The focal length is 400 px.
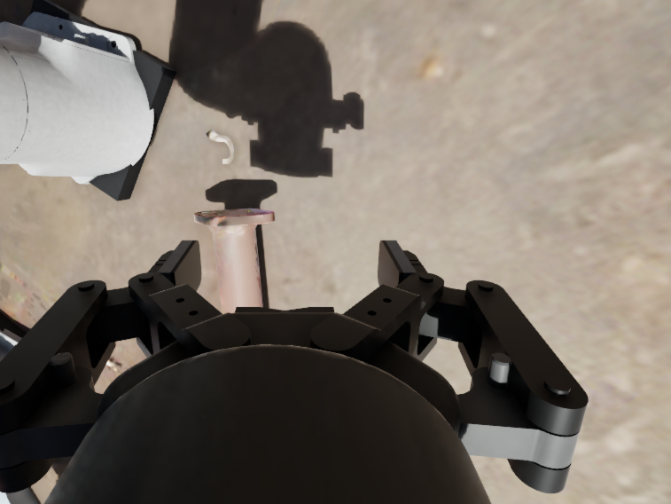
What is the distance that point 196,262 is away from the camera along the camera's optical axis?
0.176 m

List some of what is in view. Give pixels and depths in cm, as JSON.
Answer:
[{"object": "rusty brown pipe", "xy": [244, 265], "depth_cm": 38.6}]

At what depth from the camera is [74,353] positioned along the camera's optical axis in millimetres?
109

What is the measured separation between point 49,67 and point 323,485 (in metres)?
0.423

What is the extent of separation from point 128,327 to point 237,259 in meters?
0.249

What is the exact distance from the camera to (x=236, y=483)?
4.3 cm

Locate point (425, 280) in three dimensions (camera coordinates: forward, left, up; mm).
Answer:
(143, -31, -9)

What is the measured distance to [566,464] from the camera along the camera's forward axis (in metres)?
0.099

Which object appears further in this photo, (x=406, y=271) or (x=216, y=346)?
(x=406, y=271)

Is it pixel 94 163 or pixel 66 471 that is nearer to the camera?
pixel 66 471

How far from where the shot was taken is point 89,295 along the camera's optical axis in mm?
125

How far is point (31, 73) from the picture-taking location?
30.4 cm

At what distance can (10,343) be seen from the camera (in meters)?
0.561

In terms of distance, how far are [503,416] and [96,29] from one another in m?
0.527

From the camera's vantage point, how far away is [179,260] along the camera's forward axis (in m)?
0.155

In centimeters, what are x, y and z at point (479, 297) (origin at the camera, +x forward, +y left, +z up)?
(13.5, -4.5, -1.4)

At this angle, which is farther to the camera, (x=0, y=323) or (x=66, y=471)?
(x=0, y=323)

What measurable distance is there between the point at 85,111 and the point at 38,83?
0.048m
